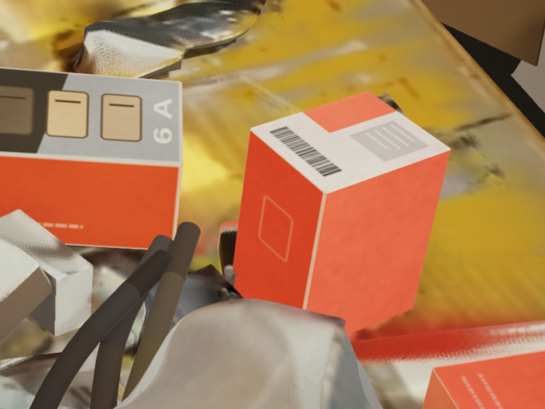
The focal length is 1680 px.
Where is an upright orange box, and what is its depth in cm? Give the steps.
Pixel: (323, 177)
Opposite edges: (243, 185), (431, 230)
Apparent span = √((431 - 243)² + (230 - 185)²) = 193 px
Physical span ≈ 7.7 cm
Depth = focal length × physical span / apparent span = 1680 × 7.7 / 193 = 67.0 cm
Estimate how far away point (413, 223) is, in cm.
65.8
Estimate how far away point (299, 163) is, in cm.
62.5
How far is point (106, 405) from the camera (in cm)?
60.6
